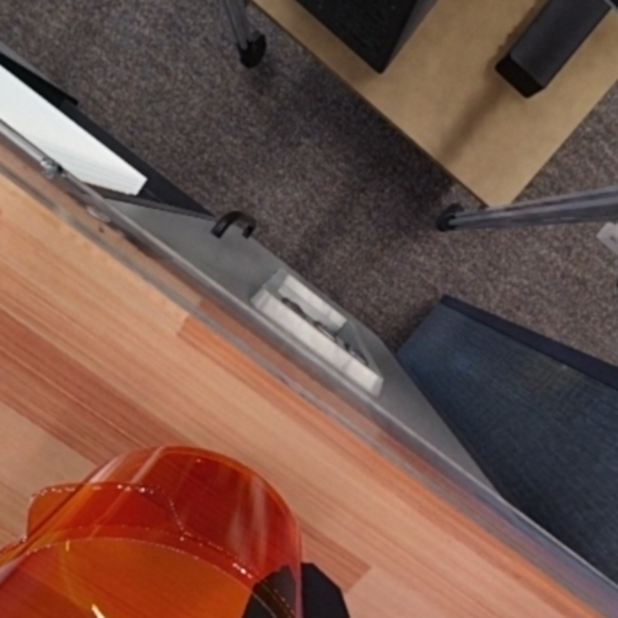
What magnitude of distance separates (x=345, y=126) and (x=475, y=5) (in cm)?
23.1

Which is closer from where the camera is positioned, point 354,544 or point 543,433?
point 354,544

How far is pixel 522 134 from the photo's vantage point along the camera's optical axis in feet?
1.46

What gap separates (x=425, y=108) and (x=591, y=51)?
20.5cm

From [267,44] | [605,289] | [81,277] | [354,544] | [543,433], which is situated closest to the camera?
[81,277]

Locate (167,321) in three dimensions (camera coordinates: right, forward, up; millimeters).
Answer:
(-50, 121, -4)

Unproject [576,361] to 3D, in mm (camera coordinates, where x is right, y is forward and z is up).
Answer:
(261, 355, -50)

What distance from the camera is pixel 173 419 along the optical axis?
128 mm

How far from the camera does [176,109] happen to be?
1.926 feet

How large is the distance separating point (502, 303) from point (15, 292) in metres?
0.71

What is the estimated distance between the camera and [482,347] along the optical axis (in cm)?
48.7

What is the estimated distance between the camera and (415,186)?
620 millimetres

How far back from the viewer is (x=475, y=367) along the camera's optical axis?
47.5 centimetres

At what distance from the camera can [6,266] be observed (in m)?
0.12

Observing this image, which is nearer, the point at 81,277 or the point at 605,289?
the point at 81,277

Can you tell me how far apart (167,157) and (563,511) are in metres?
0.69

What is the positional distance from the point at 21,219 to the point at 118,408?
2.82 inches

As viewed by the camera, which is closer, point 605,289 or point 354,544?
point 354,544

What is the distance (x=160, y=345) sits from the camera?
123 millimetres

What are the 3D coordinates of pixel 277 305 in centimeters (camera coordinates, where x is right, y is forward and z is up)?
(-2.1, 22.5, 0.4)

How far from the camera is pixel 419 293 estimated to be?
0.66 metres

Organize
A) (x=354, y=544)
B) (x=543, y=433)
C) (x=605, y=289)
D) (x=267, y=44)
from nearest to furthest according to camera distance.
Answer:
1. (x=354, y=544)
2. (x=543, y=433)
3. (x=267, y=44)
4. (x=605, y=289)

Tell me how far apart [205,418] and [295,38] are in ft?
1.55
